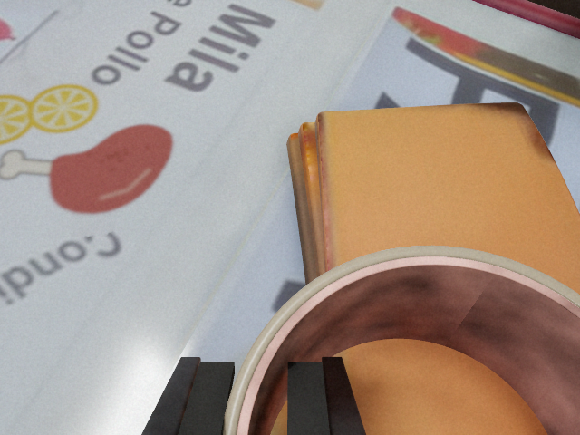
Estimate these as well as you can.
Distance of the surface at (574,169) from the lens? Report lengths in cm. Answer in JSON.
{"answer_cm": 26.9}

Report the point-to-point distance between the surface at (418,223) and the surface at (523,223). Report lengths in cm. Answer in JSON.
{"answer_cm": 4.1}

Determine the distance from the surface at (153,256) to the surface at (316,309). Report lengths in cm. Answer in JSON.
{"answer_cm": 12.2}

Compute the depth of the surface at (153,256) in camera coordinates. Report lengths in cm. Answer in JSON.
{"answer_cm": 22.1}

Judging by depth only, is the surface at (316,309) nearer to the viewer than the surface at (523,223)? Answer in JSON.
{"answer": true}

I want to know how far the surface at (418,223) is from the camera. Report lengths in cm. Answer in JSON.
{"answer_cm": 21.1}

Need depth of the surface at (134,247) from the camera. Report lengths in cm. Answer in JSON.
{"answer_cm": 22.2}

